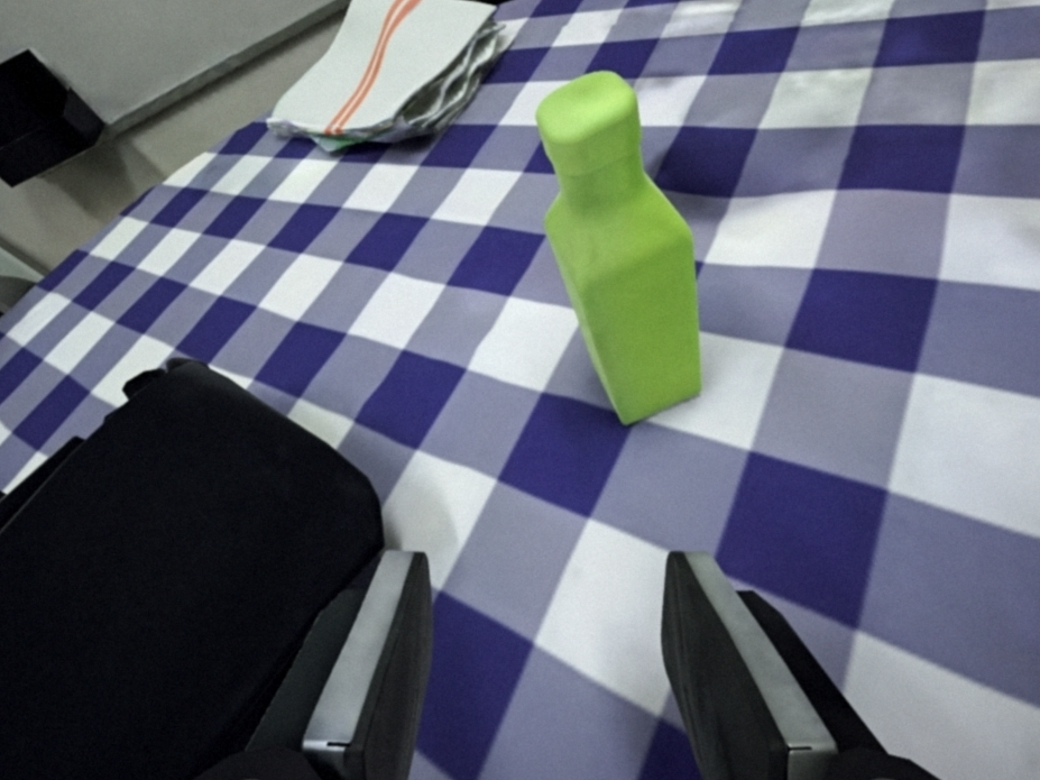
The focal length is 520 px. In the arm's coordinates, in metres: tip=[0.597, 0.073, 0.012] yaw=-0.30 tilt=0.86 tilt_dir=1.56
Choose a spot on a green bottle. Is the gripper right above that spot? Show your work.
Green bottle: at (599, 212)
Spot straight below the gripper: (621, 645)
Gap right in the image ≈ 0.019 m, after correcting for the viewing angle (in raw pixels, the point is left of the landing spot)
Gap up in the image ≈ 0.082 m
Image right, in the arm's axes = (cos(yaw), sin(yaw)) = (cos(-0.30), sin(-0.30)) = (0.955, -0.296)
Image up, in the arm's axes = (-sin(yaw), cos(yaw)) = (0.296, 0.955)
Move = gap right × image right + gap up × image up = 0.019 × (0.955, -0.296) + 0.082 × (0.296, 0.955) = (0.042, 0.073) m
Goal = tip + move = (0.597, 0.073) + (0.042, 0.073) = (0.639, 0.146) m
Distance to move = √(0.042² + 0.073²) = 0.084 m
Lined up (within 0.02 m)? 0.084 ≥ 0.02, so no
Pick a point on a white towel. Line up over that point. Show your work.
White towel: at (383, 62)
Spot straight below the gripper: (621, 645)
Gap right in the image ≈ -0.127 m
Gap up in the image ≈ 0.384 m
Image right, in the arm's axes = (cos(yaw), sin(yaw)) = (cos(-0.30), sin(-0.30)) = (0.955, -0.296)
Image up, in the arm's axes = (-sin(yaw), cos(yaw)) = (0.296, 0.955)
Move = gap right × image right + gap up × image up = -0.127 × (0.955, -0.296) + 0.384 × (0.296, 0.955) = (-0.008, 0.404) m
Goal = tip + move = (0.597, 0.073) + (-0.008, 0.404) = (0.589, 0.477) m
Distance to move = √((-0.008)² + 0.404²) = 0.404 m
Lined up already (within 0.02 m)? 0.404 ≥ 0.02, so no
